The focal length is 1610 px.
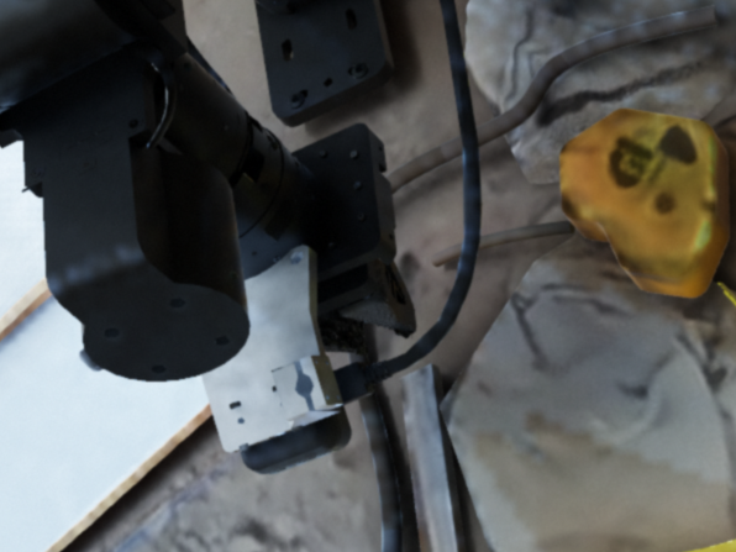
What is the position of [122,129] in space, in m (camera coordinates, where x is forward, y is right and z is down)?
(0.539, -0.082, -0.049)

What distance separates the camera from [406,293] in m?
0.73

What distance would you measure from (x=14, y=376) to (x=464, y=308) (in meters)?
0.26

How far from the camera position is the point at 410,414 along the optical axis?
756 mm

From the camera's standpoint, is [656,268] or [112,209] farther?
[656,268]

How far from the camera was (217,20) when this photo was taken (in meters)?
0.96

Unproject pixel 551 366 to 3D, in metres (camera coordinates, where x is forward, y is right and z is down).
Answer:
(0.732, 0.083, 0.041)

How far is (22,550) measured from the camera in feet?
2.69

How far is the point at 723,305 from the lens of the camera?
70.5 centimetres

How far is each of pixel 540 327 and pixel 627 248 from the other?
2.48 inches

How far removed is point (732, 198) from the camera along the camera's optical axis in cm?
73.0

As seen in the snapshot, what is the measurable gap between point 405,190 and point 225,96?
244mm

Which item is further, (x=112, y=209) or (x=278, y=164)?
(x=278, y=164)

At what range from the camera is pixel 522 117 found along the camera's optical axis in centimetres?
78.8

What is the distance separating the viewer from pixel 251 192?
61.1cm

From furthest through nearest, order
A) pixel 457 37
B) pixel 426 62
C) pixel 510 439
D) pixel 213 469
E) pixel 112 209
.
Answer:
pixel 426 62, pixel 213 469, pixel 510 439, pixel 457 37, pixel 112 209

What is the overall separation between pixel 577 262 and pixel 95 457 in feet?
0.88

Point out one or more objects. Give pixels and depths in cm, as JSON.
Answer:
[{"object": "thin grey offcut", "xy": [442, 515], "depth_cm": 72.3}]
